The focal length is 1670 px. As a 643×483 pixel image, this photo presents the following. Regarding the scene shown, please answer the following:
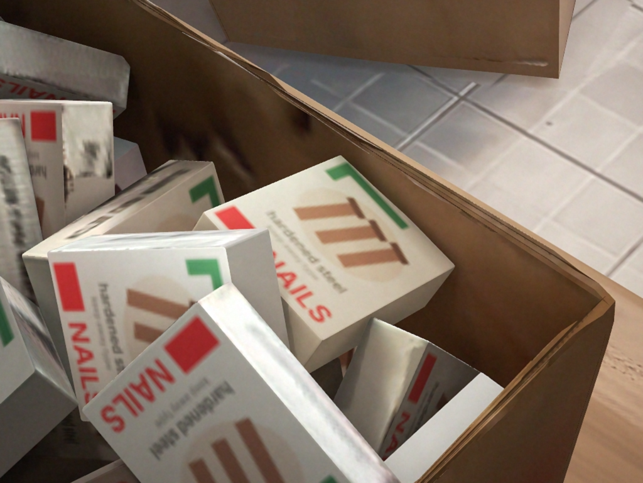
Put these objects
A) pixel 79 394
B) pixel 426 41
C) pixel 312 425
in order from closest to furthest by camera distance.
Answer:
pixel 312 425, pixel 79 394, pixel 426 41

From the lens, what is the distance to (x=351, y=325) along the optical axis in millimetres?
608

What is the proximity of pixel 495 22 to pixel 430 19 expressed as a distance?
0.08 m

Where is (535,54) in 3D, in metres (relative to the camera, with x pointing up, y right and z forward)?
(0.235, 0.269, 2.096)

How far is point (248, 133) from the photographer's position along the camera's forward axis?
28.11 inches

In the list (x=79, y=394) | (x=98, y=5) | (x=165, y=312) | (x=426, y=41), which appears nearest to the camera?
(x=165, y=312)

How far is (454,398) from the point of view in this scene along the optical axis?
622 millimetres

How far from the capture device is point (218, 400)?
0.56 metres

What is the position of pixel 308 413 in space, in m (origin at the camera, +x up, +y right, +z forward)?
(-0.057, -0.004, 0.553)

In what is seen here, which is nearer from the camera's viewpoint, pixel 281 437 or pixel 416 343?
pixel 281 437

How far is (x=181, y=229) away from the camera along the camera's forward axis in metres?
0.68

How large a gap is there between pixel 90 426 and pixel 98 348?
0.05m

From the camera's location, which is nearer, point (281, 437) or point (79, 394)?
point (281, 437)

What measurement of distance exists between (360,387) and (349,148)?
106 millimetres

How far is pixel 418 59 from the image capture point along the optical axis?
213.7cm

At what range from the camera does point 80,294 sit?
62.1 centimetres

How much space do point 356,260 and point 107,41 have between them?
0.18 meters

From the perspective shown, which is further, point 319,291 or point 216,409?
point 319,291

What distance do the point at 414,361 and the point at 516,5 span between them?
144.7cm

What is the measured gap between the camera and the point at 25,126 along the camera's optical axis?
0.69 metres

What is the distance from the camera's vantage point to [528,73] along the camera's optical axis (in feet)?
7.02

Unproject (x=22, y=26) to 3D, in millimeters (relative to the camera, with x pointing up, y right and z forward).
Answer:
(101, -141, 786)

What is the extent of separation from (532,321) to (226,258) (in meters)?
0.14
